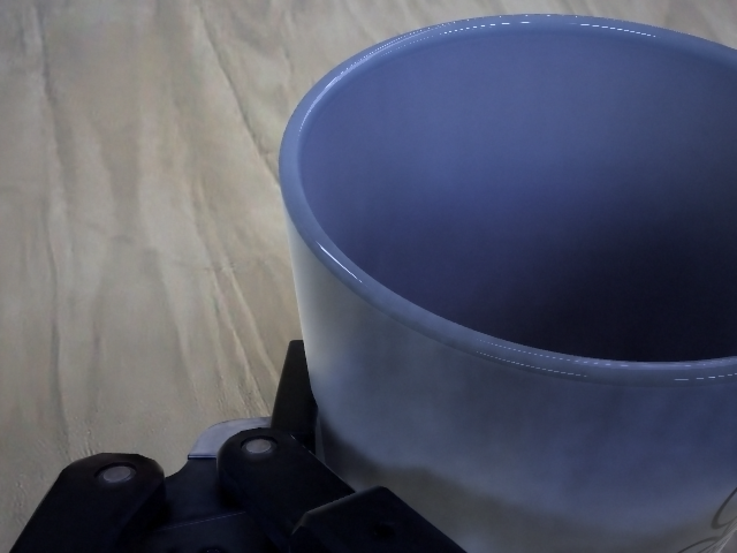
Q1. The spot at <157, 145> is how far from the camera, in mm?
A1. 334 mm

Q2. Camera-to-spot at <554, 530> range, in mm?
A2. 106 mm

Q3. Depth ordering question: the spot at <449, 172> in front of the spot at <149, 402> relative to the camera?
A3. yep

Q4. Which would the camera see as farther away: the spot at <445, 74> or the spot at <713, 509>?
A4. the spot at <445, 74>

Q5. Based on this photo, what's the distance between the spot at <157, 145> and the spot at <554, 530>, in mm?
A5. 267 mm

